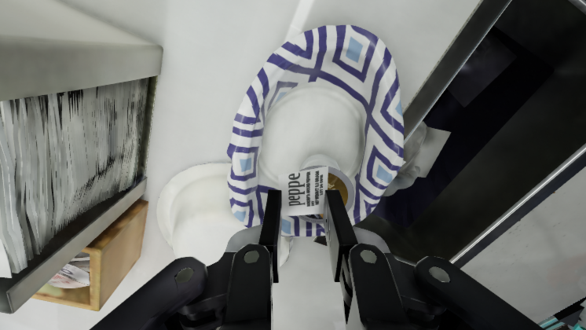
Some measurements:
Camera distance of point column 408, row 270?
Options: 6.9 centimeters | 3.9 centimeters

6.9 centimeters

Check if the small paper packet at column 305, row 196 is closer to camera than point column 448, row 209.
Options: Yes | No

Yes

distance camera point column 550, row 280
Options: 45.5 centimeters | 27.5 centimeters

27.5 centimeters

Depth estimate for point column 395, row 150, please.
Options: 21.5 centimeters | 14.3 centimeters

14.3 centimeters

